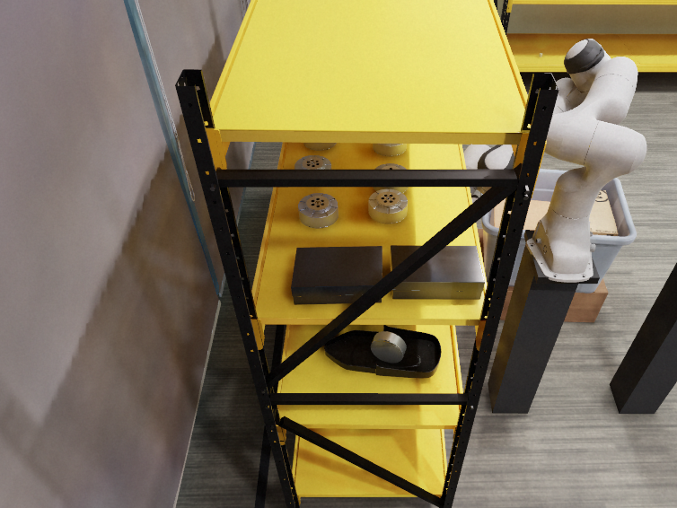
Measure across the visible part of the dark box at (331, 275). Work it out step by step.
True span ≈ 18.0 cm
Edges: (292, 276), (382, 274)
Span in the image = √((382 − 292)² + (276 − 274)²) = 90 px
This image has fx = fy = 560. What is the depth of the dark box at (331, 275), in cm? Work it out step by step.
Distance from the camera = focal length × true span / span in the image = 560 × 18.0 / 90 = 112.0 cm
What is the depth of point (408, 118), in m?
0.838
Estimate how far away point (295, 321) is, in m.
1.130
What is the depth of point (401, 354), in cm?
151.4
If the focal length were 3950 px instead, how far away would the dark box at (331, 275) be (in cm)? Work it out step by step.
Distance from the camera = focal length × true span / span in the image = 3950 × 18.0 / 90 = 790.0 cm
